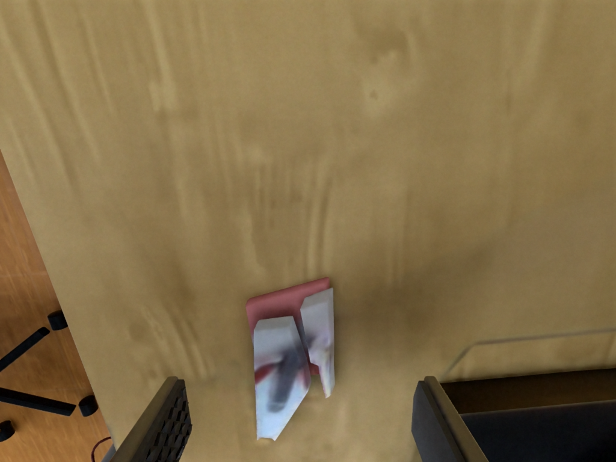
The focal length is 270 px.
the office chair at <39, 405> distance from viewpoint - 0.958 m
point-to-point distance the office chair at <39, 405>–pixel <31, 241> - 0.592 m
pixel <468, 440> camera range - 0.075 m
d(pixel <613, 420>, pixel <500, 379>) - 0.044 m
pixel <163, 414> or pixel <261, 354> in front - pixel <163, 414>
